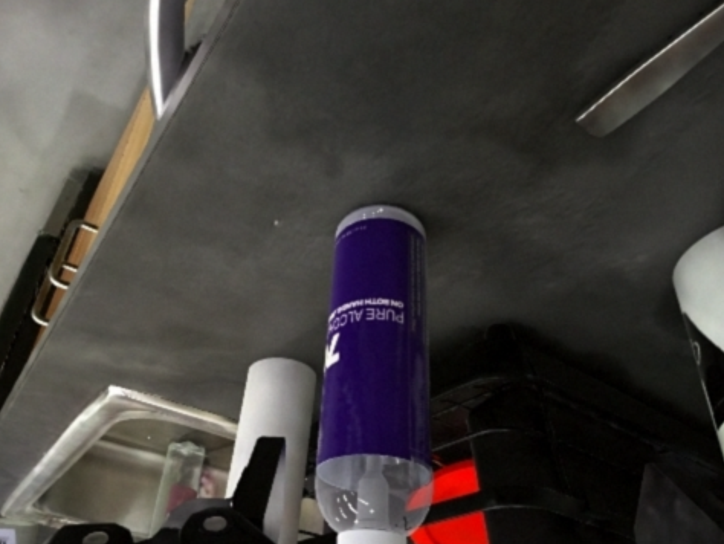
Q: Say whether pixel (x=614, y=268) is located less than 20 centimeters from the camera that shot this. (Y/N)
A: N.
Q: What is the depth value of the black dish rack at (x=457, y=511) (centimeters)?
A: 31.1 centimeters.
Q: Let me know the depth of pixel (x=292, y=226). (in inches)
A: 13.0 inches.
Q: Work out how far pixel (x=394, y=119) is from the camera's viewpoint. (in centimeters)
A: 27.1 centimeters.
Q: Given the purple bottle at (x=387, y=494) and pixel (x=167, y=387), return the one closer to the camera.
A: The purple bottle at (x=387, y=494).
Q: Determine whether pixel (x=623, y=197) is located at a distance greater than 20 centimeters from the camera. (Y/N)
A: Y.
